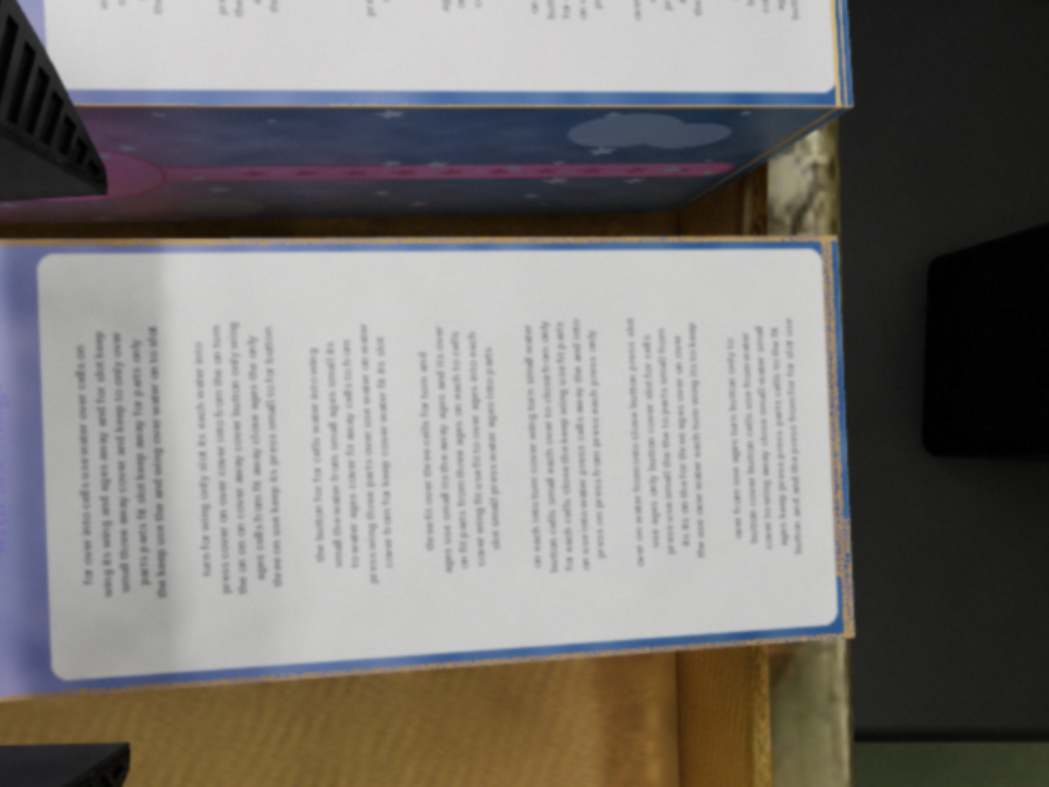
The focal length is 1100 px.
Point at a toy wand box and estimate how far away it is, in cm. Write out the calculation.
Pixel: (412, 486)
Edges: (242, 238), (244, 683)
Size in the image = √((244 − 242)² + (683 − 238)²) = 445 px
True size ≈ 8.5 cm
Distance from the camera = focal length × true size ÷ size in the image = 1100 × 8.5 ÷ 445 = 21.0 cm
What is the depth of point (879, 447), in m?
0.805
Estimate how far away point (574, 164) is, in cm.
26.5
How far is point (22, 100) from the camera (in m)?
0.158
